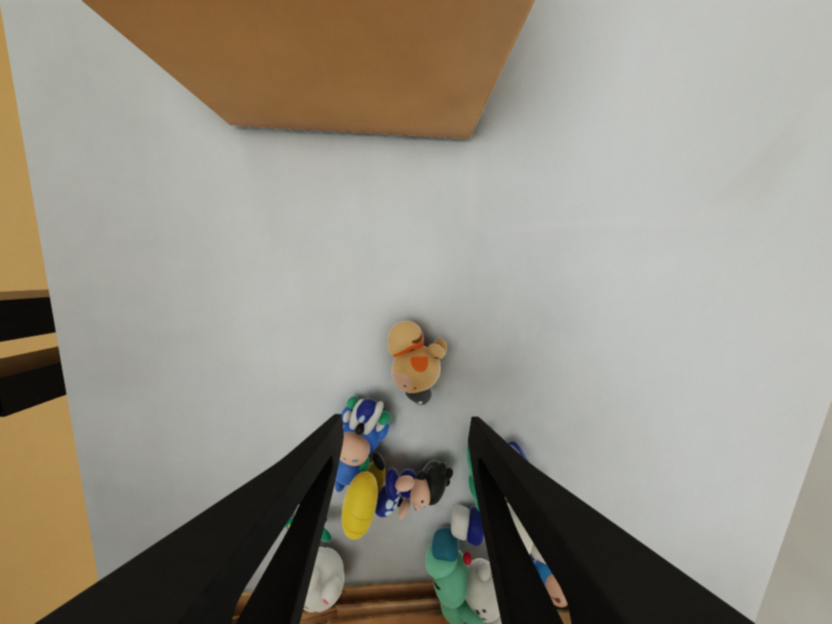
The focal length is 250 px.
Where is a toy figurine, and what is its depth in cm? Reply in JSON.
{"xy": [428, 487], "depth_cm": 17.5}
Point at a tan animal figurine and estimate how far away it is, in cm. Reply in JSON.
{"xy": [415, 374], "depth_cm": 15.3}
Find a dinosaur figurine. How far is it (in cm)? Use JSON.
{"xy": [442, 554], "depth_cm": 19.0}
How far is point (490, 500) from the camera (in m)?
0.083
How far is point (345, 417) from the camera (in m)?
0.175
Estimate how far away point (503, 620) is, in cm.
6.9
